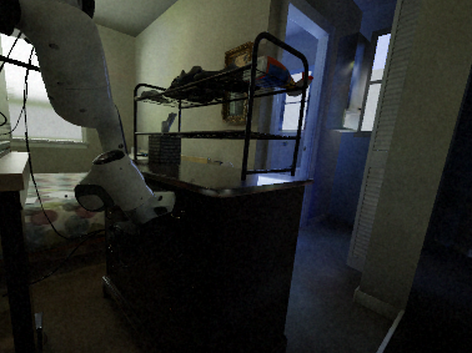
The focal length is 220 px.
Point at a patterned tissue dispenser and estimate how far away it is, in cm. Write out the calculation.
Position in the image: (169, 150)
Endpoints: (148, 139), (180, 139)
Size in pixels = 180 - 148 = 32 px
Actual size ≈ 14.5 cm
Distance = focal length · actual size / size in pixels = 220 · 14.5 / 32 = 99.7 cm
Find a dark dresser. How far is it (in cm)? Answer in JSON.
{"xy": [186, 351], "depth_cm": 69.8}
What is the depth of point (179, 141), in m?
1.02
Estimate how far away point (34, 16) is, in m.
0.33
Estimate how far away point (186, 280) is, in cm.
66.3
